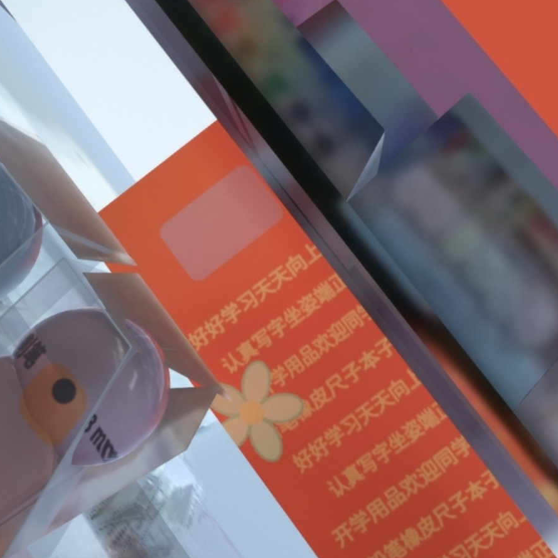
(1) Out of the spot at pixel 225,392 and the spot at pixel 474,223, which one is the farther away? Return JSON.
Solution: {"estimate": "spot at pixel 225,392"}
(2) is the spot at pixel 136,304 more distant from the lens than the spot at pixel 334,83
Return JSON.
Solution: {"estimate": true}
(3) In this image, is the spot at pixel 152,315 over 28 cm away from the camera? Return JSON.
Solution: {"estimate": true}
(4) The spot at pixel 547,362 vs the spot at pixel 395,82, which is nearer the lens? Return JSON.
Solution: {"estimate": "spot at pixel 547,362"}
